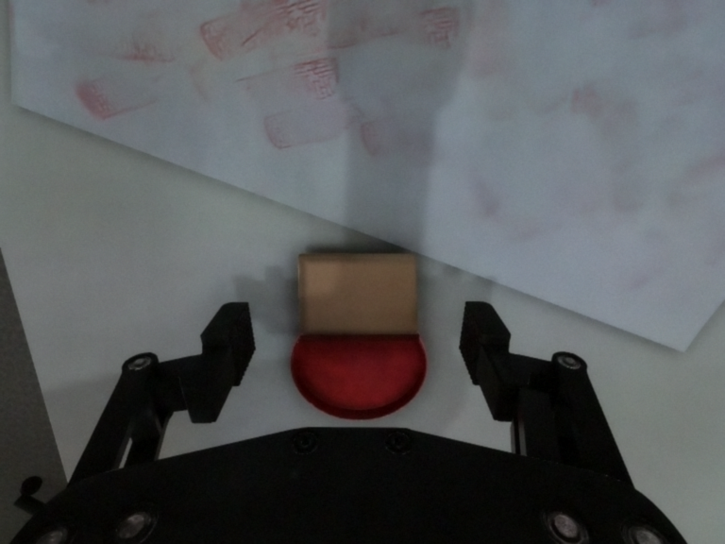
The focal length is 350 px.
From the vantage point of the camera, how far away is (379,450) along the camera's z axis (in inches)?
2.31

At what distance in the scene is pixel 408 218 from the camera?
0.142 meters

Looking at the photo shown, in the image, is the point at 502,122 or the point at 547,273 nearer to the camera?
the point at 502,122

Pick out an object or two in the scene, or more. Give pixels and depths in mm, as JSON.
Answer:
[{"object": "tan rectangular block", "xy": [364, 307], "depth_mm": 131}]

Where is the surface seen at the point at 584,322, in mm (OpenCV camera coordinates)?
(104, 24, 164)

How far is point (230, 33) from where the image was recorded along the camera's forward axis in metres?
0.117

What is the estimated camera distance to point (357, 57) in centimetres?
12.0

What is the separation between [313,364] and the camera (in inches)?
6.42

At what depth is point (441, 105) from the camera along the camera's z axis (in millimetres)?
126

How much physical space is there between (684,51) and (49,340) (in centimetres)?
28.6

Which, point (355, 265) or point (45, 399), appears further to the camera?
point (45, 399)

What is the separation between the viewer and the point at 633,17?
4.54 inches

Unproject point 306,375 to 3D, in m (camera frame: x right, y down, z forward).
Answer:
(-0.027, 0.050, 0.168)

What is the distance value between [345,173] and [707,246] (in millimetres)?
154

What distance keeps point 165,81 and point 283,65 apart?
0.139ft

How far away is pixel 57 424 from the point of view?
18.8 centimetres

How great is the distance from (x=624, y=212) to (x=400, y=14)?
11.4 cm

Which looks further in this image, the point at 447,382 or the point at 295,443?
the point at 447,382
